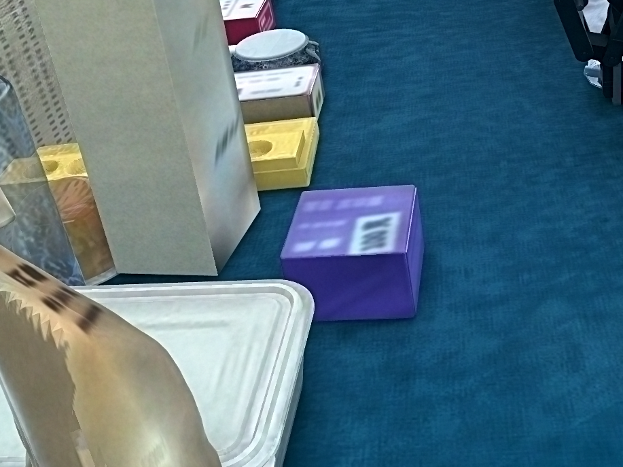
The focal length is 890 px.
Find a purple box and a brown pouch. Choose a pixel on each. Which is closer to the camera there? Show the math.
Purple box: at (363, 242), depth ≈ 47.5 cm
Brown pouch: at (115, 437), depth ≈ 25.0 cm
Compare the depths: 25.0 < 47.5
Answer: brown pouch
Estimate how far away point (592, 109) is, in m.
0.67
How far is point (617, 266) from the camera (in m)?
0.50
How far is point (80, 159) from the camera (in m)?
0.65
